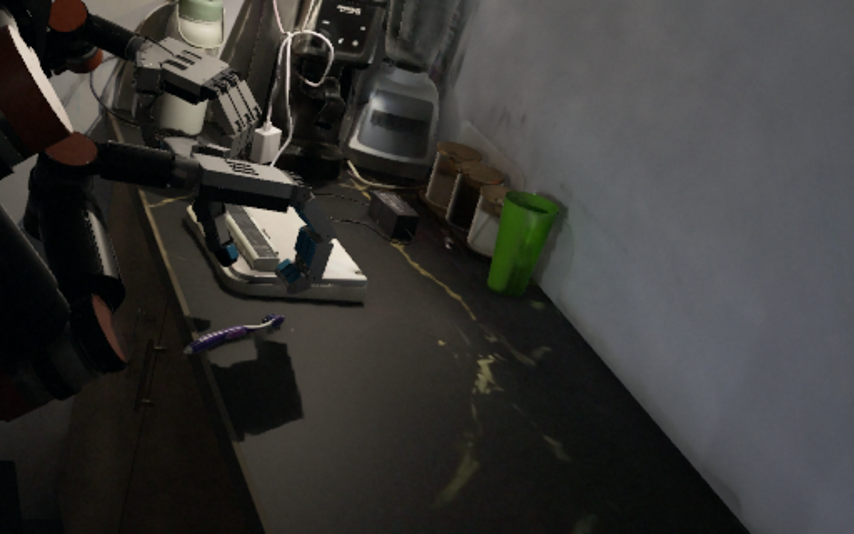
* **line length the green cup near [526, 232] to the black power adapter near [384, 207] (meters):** 0.28
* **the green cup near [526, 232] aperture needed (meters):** 0.07
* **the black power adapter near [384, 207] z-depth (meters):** 2.25
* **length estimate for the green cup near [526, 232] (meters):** 0.17
